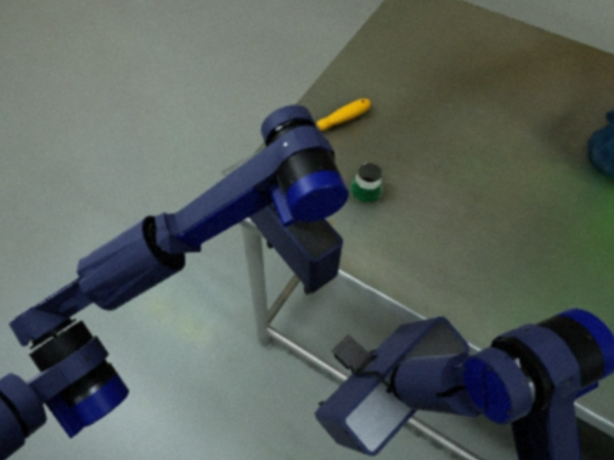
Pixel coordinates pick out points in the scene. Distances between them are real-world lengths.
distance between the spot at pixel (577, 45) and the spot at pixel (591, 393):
0.74 m
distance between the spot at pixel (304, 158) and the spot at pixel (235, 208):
0.09 m
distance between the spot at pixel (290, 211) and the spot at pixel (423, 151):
0.60 m
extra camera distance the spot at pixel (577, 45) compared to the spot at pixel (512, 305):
0.30 m
